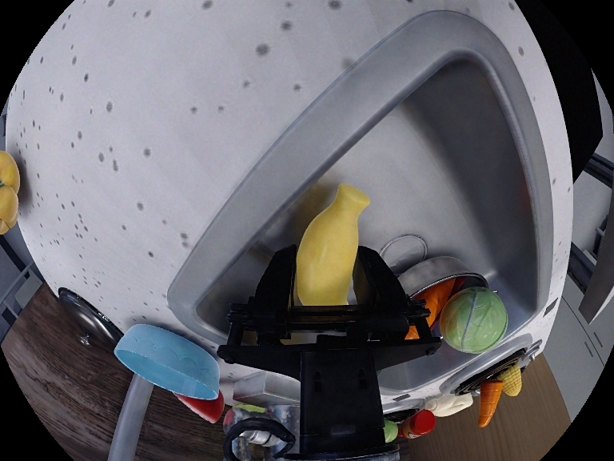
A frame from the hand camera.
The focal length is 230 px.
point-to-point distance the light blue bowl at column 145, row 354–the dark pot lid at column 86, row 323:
3.9 inches
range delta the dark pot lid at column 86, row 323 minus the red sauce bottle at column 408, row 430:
-3.6 inches
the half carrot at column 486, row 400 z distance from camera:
5.8 inches
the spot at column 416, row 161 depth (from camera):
4.9 inches
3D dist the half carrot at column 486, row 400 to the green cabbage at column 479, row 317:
6.6 inches
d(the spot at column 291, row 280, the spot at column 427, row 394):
11.2 inches
